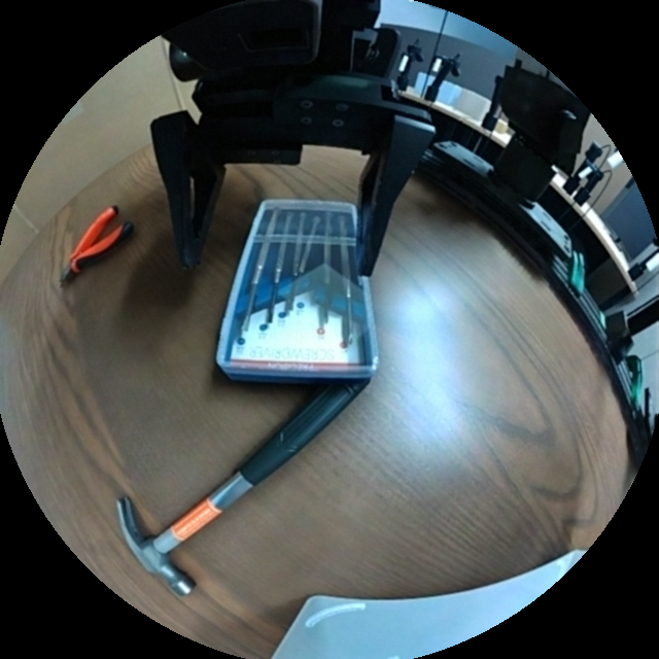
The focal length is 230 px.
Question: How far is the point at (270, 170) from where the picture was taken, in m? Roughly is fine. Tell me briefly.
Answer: Roughly 0.20 metres.

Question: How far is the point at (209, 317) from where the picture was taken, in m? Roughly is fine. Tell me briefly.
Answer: Roughly 0.13 metres.

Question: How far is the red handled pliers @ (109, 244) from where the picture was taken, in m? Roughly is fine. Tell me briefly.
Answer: Roughly 0.14 metres.

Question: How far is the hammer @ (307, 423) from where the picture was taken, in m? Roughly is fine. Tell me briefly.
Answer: Roughly 0.10 metres.

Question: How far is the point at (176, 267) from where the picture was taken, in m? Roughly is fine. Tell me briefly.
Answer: Roughly 0.14 metres.

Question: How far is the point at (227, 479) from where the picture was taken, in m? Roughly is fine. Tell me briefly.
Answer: Roughly 0.10 metres.

